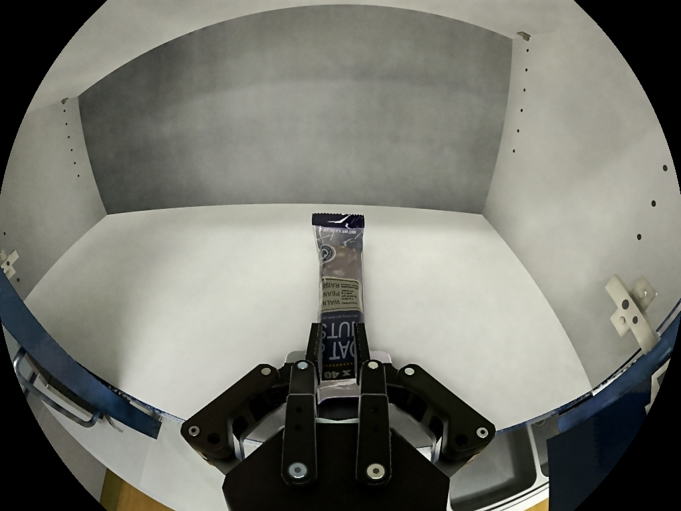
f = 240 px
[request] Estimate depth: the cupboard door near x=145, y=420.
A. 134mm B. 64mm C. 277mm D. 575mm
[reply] A.
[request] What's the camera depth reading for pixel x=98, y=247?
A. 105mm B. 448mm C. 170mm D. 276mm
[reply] D.
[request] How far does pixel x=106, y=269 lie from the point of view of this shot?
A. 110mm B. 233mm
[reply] B.
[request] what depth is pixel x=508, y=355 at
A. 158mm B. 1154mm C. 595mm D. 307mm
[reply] A.
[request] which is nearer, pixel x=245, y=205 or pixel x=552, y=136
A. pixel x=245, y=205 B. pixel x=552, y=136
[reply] B.
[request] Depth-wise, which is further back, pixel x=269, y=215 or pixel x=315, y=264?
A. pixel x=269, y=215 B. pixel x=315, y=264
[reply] A.
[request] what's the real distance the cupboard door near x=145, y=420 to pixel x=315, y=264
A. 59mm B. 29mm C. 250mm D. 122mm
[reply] C.
